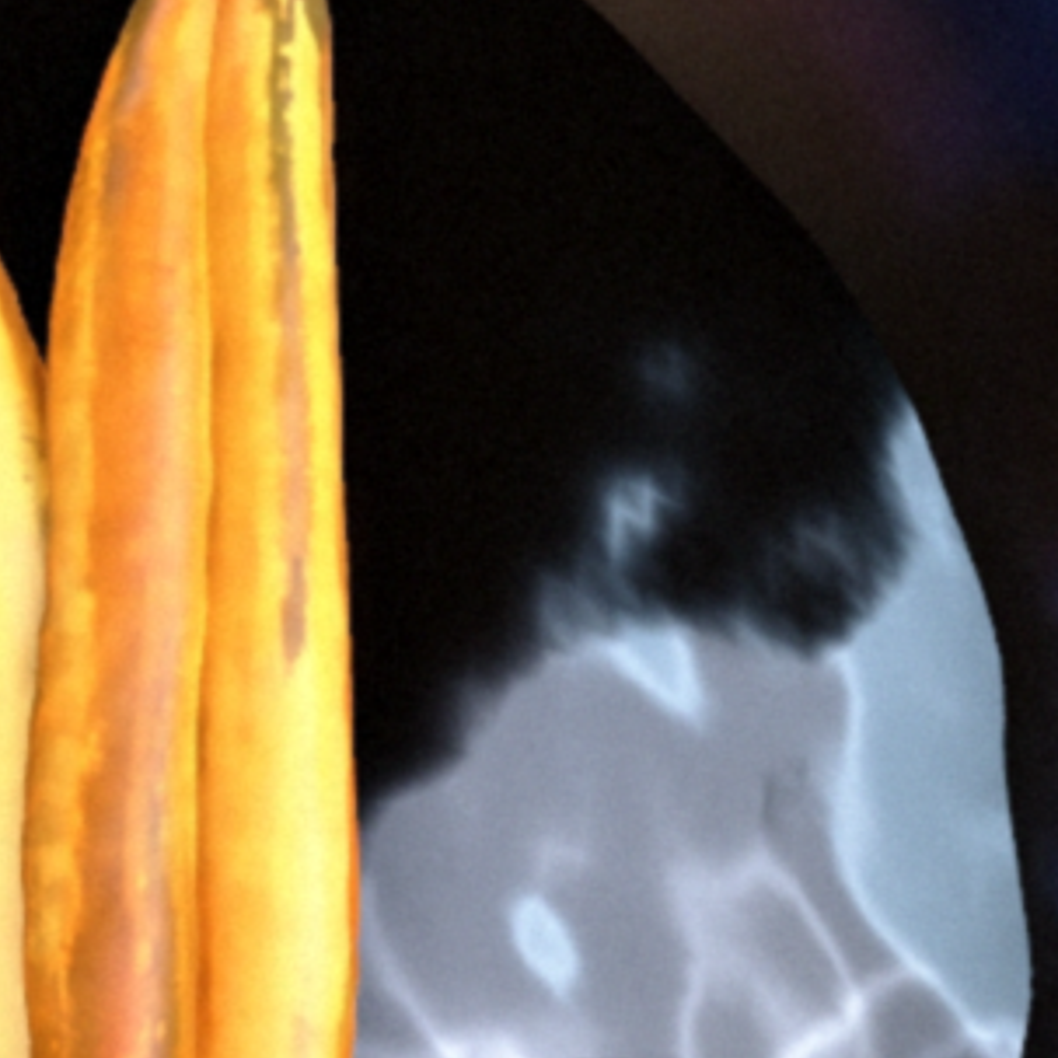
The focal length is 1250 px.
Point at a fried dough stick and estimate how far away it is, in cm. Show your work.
Pixel: (162, 602)
Opposite edges: (45, 546), (344, 546)
Span in pixels = 344 - 45 = 299 px
Physical span ≈ 5.9 cm
Depth = focal length × physical span / span in pixels = 1250 × 5.9 / 299 = 24.7 cm
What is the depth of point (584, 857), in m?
0.260
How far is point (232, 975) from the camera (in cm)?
23.4
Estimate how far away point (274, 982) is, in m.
0.233
